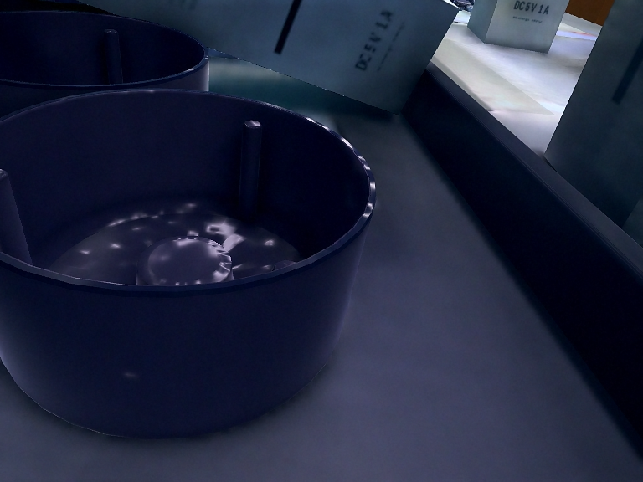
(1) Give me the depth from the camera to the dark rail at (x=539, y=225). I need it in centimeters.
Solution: 15.4 cm
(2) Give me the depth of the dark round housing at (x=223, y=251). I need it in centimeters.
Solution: 13.0 cm
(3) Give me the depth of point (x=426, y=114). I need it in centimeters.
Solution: 24.3 cm
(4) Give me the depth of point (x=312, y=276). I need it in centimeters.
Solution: 8.5 cm
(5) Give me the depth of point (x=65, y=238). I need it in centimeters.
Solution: 13.7 cm
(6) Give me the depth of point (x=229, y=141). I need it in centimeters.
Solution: 15.0 cm
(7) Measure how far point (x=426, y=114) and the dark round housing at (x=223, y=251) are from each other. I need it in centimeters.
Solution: 15.5 cm
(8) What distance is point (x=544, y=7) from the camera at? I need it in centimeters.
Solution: 40.3 cm
